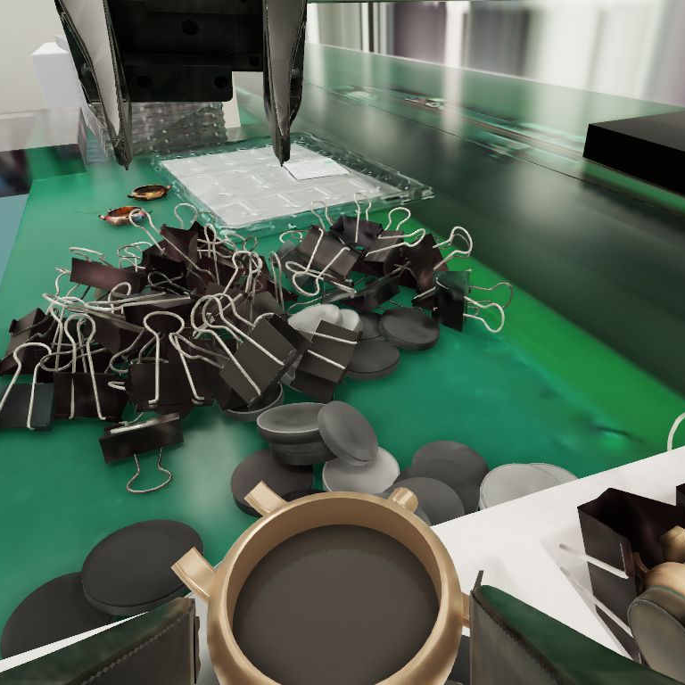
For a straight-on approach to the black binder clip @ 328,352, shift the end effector 0.7 inches left and 0.4 inches up.
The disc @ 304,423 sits 7.6 inches from the gripper's fingertips.
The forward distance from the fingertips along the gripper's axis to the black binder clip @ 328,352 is 9.0 inches.
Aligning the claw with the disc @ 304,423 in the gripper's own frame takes 1.1 inches left and 0.8 inches down.
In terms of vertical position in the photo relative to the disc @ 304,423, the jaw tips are further down.
